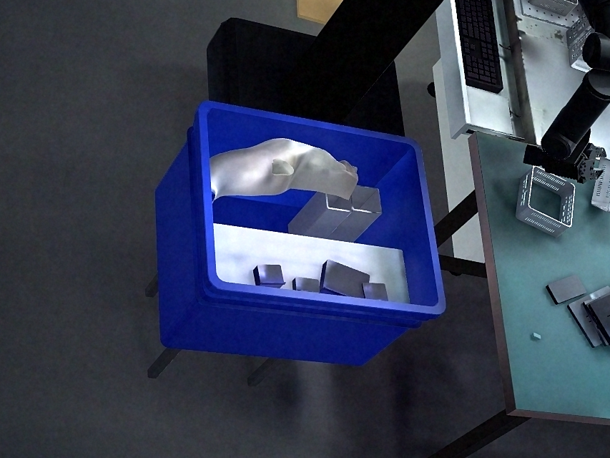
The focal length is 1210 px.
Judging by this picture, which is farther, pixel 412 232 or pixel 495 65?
pixel 495 65

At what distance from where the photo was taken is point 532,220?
9.928 feet

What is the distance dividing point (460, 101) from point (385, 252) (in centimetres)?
48.8

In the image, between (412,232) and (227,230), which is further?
(412,232)

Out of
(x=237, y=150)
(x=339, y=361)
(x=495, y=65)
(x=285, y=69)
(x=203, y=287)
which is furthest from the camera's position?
(x=285, y=69)

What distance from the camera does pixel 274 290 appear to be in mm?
2713

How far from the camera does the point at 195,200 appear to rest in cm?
285.1

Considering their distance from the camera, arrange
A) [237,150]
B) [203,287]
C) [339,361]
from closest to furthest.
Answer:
[203,287] → [237,150] → [339,361]

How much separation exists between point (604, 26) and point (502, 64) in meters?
0.841

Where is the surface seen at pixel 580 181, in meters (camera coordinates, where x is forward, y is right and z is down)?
(2.975, 0.675, -0.117)

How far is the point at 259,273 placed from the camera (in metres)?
2.795

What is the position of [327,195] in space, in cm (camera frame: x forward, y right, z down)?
(316.7, 6.0, -8.9)

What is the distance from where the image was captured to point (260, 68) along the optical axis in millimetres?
3592

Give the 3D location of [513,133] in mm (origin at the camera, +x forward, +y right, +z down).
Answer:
(3300, 566, -260)

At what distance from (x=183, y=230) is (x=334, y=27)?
2.581 ft

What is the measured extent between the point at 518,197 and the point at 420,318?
16.43 inches

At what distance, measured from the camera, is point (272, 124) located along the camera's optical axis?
2969 millimetres

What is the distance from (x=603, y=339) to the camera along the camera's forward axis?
2942mm

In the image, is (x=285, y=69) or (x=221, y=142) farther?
(x=285, y=69)

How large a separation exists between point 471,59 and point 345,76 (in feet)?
1.149

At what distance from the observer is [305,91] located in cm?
343.7

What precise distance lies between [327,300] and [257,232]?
0.255 meters

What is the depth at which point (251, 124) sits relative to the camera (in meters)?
2.961
